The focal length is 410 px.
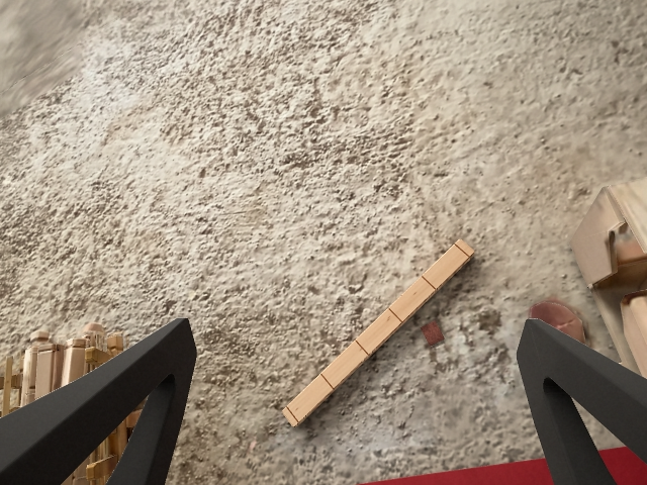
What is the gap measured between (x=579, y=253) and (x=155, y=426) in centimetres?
69.7

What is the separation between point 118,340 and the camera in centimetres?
78.9

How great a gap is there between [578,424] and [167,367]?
95mm

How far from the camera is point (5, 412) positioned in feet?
2.447

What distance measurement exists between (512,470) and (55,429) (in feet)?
2.290

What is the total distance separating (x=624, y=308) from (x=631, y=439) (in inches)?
24.02

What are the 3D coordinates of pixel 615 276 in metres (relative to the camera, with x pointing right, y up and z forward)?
(0.439, -0.051, 0.615)

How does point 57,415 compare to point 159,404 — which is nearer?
point 57,415

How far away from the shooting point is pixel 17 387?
2.579ft

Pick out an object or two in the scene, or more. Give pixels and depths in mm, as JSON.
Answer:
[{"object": "segmented wooden slat", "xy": [381, 324], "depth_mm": 686}]

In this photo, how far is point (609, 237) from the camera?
0.532 m

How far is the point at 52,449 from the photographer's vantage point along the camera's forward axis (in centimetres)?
6.1

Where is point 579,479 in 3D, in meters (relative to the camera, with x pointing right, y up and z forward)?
(0.054, -0.050, 0.086)

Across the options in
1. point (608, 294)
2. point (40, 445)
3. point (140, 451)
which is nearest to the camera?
point (40, 445)

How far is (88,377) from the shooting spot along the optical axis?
3.05 inches

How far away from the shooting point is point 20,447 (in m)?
0.058

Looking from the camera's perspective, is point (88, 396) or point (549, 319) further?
point (549, 319)

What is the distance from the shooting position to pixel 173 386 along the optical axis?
0.102 meters
